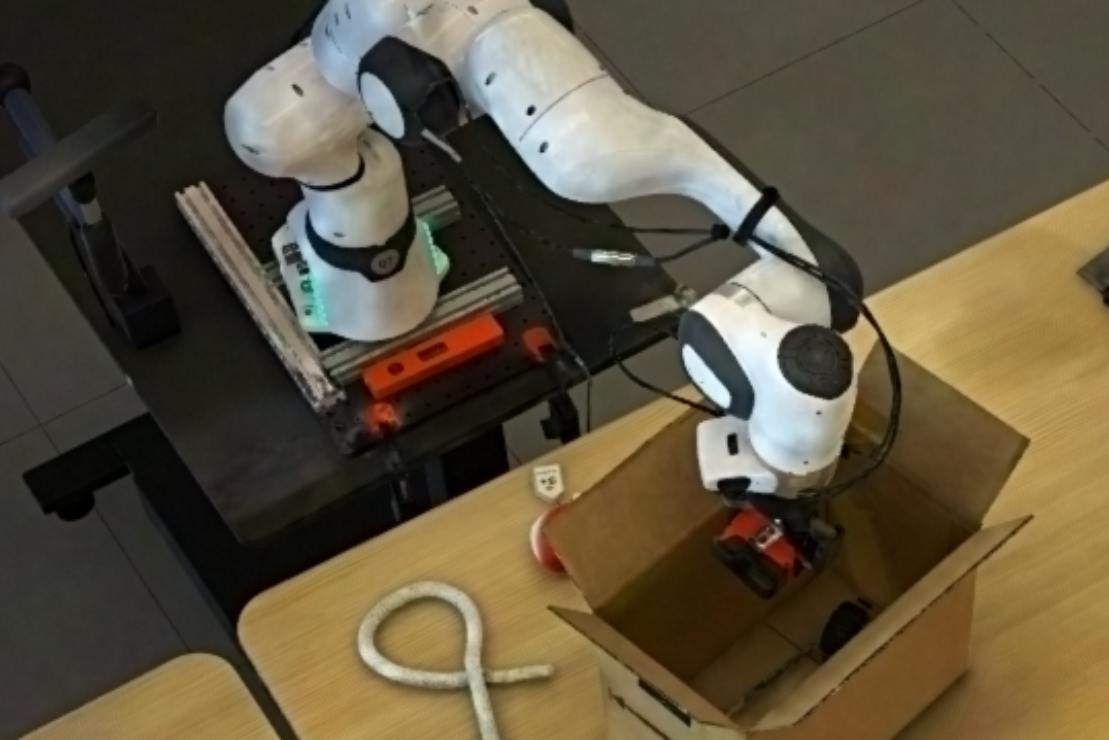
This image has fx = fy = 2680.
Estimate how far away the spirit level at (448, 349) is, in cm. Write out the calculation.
Physical span ≈ 16.9 cm
Endpoints: (366, 386), (500, 326)
Apparent span = √((500 − 366)² + (386 − 326)²) = 147 px
Distance = focal length × physical span / apparent span = 2680 × 16.9 / 147 = 308.1 cm
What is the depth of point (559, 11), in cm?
252.8
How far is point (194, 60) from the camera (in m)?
3.38
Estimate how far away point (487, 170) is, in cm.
326.3
